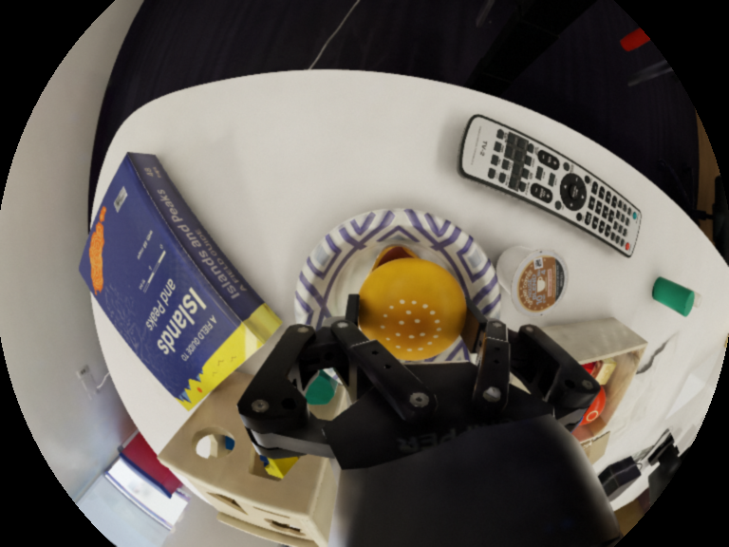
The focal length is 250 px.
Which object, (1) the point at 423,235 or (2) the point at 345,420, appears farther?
(1) the point at 423,235

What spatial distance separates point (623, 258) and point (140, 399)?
2.631 feet

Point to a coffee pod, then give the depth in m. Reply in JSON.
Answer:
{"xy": [541, 292], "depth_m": 0.147}

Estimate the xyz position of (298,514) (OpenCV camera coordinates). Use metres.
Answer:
(-0.042, 0.152, 0.106)

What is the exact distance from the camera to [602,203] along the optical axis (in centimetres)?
14.2

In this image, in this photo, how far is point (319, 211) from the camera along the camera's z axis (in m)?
0.20

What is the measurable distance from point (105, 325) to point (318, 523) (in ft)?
1.58

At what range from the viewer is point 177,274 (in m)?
0.18

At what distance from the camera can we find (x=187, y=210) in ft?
0.66

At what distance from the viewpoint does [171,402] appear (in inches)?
12.04

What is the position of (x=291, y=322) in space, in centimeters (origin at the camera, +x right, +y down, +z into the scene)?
(-6.7, 4.5, 22.6)

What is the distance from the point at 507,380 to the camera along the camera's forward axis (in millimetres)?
74

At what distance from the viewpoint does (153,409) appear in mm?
332

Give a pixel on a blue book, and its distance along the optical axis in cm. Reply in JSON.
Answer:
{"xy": [140, 246], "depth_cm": 17.5}

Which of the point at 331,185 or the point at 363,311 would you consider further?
the point at 331,185

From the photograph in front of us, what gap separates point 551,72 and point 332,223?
1.27 metres

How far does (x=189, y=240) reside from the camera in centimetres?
18.2

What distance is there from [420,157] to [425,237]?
64 mm

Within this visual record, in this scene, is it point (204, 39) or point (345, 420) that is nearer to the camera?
point (345, 420)
